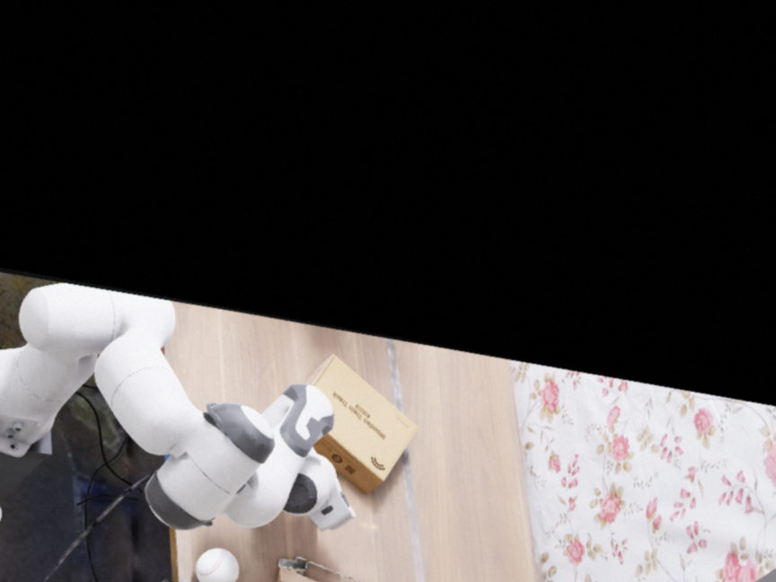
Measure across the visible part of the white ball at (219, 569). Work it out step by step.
Physical size: about 7.2 cm
Endpoints: (195, 569), (238, 569)
Size in pixels = 238 - 195 = 43 px
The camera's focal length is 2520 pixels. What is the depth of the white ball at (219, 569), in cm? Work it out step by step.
Depth = focal length * physical size / size in pixels = 2520 * 7.2 / 43 = 422.0 cm
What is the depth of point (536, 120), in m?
2.794
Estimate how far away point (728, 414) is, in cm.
426.5
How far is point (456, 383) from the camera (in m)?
4.725
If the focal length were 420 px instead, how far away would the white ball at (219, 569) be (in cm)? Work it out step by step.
Depth = focal length * physical size / size in pixels = 420 * 7.2 / 43 = 70.3 cm
